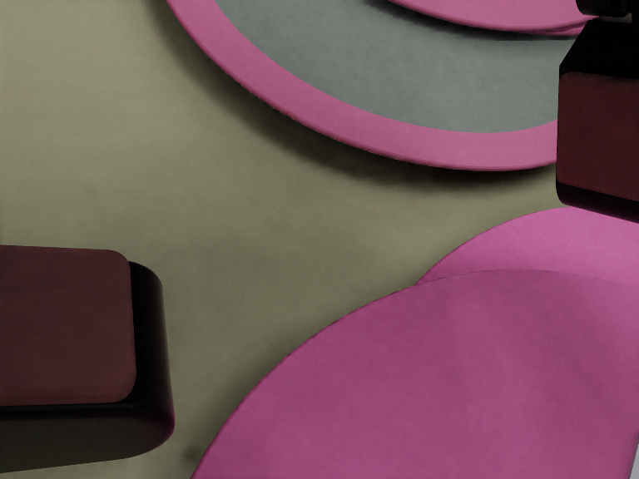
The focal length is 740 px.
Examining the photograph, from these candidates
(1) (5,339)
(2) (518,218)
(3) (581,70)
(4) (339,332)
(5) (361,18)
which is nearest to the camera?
(1) (5,339)

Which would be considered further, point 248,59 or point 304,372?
point 248,59

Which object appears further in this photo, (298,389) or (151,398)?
(298,389)

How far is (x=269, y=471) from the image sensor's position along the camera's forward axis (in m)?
0.121

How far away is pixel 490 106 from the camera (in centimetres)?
20.8

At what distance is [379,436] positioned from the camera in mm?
129

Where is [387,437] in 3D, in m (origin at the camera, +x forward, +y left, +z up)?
(0.129, -0.012, -0.035)

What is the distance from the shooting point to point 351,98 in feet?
0.644

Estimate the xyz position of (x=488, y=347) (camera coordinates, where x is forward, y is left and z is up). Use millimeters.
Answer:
(143, -33, -21)

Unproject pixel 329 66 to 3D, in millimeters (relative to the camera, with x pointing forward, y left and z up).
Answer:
(200, -3, 47)

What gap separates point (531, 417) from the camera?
13.8cm

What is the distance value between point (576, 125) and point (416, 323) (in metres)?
0.048

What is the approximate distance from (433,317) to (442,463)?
0.028 m

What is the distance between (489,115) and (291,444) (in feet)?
0.390

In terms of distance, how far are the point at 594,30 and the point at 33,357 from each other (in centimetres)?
9.7

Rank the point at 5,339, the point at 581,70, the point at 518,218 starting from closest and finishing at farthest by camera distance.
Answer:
the point at 5,339, the point at 581,70, the point at 518,218

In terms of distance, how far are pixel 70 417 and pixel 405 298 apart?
7.3 cm

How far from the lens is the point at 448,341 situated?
14.2 centimetres

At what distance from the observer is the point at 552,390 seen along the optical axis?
142 millimetres

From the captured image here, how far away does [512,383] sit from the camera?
14.0 centimetres

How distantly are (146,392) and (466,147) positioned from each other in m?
0.128

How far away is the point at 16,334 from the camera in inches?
3.49

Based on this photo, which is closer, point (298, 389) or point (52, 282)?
point (52, 282)
